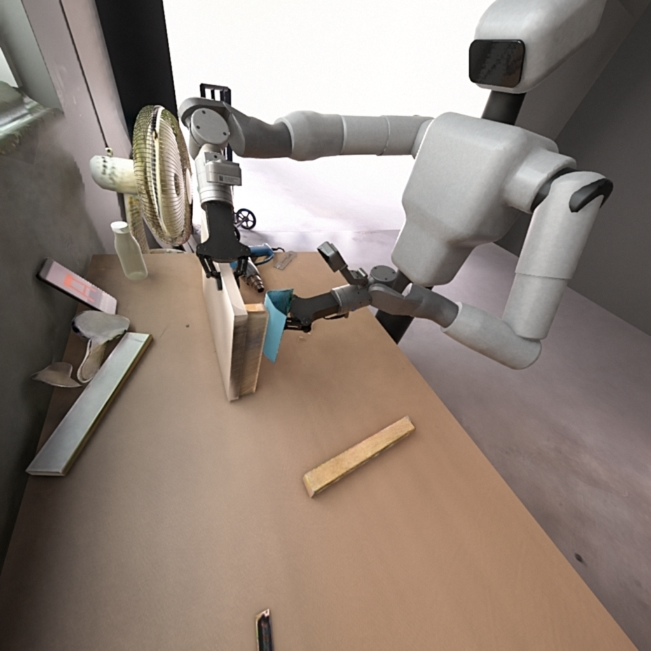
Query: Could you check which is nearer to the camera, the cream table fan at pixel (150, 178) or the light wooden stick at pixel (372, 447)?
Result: The light wooden stick is closer.
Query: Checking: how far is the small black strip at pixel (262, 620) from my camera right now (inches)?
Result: Looks like 12.8 inches.
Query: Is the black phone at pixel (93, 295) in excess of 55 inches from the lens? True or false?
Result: False.
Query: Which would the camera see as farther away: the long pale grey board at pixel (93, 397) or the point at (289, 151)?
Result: The point at (289, 151) sits farther back.
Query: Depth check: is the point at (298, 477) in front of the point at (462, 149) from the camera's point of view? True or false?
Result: True.
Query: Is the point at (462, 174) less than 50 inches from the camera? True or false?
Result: True.
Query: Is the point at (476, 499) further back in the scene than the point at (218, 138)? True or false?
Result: True.
